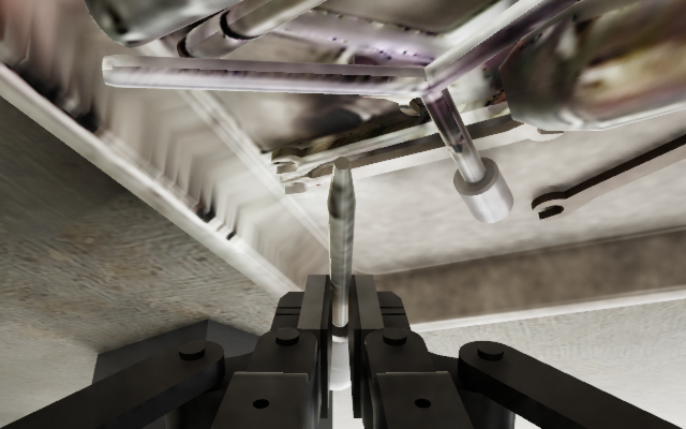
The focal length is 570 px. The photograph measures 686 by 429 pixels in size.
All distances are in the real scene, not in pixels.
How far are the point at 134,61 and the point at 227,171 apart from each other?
2.79 inches

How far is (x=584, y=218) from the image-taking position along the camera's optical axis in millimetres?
278

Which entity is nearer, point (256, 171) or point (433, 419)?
point (433, 419)

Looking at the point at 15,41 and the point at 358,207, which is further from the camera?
the point at 358,207

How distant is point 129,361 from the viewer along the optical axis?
0.440m

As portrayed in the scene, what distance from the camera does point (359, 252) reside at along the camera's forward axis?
0.310 m

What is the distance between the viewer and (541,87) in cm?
15.4

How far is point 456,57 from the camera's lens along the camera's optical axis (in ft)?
0.552

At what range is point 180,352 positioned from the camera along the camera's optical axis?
10.7cm

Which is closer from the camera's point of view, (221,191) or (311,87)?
(311,87)

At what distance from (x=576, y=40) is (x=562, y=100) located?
1.6cm

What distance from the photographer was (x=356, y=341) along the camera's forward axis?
0.123 metres

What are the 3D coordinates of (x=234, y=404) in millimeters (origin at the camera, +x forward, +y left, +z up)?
(84, 16, -28)

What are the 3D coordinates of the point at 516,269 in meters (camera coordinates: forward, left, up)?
(0.311, -0.095, -0.030)

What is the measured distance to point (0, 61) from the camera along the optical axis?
14.6 centimetres

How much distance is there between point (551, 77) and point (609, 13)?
0.021 meters

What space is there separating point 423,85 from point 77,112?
0.340ft
